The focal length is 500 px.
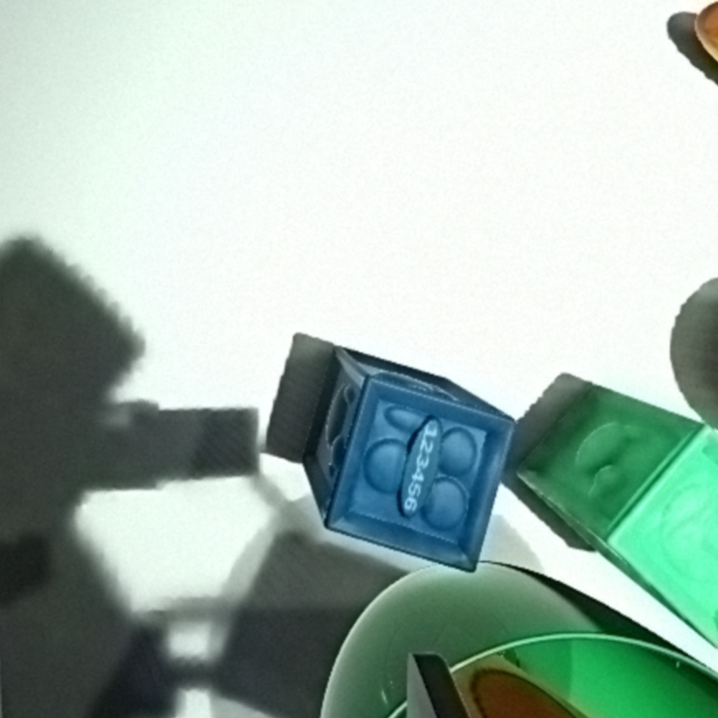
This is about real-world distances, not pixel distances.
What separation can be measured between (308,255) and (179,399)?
87mm

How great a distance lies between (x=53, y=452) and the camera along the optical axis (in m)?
0.211

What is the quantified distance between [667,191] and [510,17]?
108 millimetres

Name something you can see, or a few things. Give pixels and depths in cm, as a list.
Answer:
- green block (713, 520): 23.2 cm
- blue block (394, 449): 19.5 cm

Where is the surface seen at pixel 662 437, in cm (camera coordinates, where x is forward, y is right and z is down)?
(23.5, 10.1, 1.8)

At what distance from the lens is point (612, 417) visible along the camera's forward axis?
0.841ft

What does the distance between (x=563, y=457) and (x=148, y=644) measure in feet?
0.644

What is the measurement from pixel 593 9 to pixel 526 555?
0.822 ft

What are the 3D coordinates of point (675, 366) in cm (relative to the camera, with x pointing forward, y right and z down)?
(28.0, 13.1, -0.9)

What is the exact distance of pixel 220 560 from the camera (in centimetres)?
24.3

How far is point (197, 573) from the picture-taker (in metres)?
0.241

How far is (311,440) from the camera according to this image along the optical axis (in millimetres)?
237

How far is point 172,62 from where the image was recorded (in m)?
0.183

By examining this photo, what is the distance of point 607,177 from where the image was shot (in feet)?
0.826

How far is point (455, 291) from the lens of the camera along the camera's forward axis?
0.244 meters
